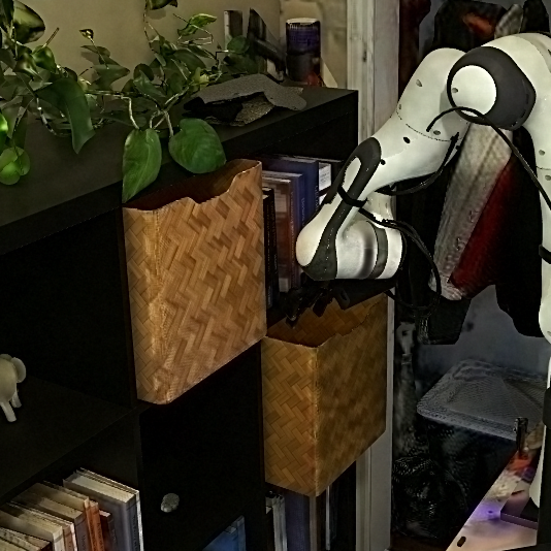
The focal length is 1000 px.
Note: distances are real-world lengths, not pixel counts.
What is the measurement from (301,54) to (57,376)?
99.7 cm

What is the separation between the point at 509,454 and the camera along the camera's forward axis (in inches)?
116.09

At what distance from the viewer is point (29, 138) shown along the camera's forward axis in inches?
66.99

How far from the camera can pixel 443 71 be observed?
1.414 metres

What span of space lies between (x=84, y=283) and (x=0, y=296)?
0.681 feet

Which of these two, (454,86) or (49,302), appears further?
(49,302)

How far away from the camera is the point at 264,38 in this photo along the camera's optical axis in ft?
7.729

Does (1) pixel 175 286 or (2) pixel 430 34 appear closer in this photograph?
(1) pixel 175 286

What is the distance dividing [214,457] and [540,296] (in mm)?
958

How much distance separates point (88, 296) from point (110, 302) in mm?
47

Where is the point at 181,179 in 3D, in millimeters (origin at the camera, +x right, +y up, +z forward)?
(-149, 152, 1576)

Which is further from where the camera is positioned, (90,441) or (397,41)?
(397,41)

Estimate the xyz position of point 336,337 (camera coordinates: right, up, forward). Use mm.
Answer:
(116, -118, 1898)

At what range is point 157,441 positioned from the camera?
6.921ft

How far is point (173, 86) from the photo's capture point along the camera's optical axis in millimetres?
1881

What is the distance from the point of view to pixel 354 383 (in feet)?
6.574

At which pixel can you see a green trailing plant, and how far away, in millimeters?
(72, 101), 1425 millimeters

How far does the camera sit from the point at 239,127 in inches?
68.70
